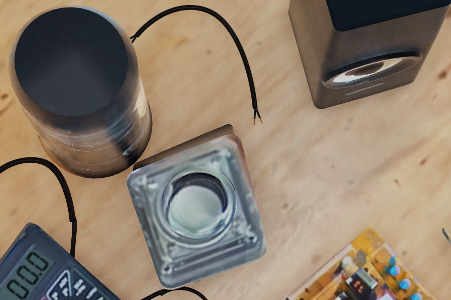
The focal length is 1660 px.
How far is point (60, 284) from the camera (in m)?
1.026
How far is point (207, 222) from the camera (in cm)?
101.1
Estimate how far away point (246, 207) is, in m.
1.013
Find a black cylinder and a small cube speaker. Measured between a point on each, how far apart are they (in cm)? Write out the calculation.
Black cylinder: pixel (71, 83), depth ≈ 88.3 cm
Small cube speaker: pixel (181, 224), depth ≈ 101.0 cm
Offset across the image ≈ 9.9 cm
Depth offset = 101.0 - 88.3 = 12.7 cm
Straight-line distance = sqrt(offset across the image^2 + depth offset^2) = sqrt(9.9^2 + 12.7^2) = 16.1 cm
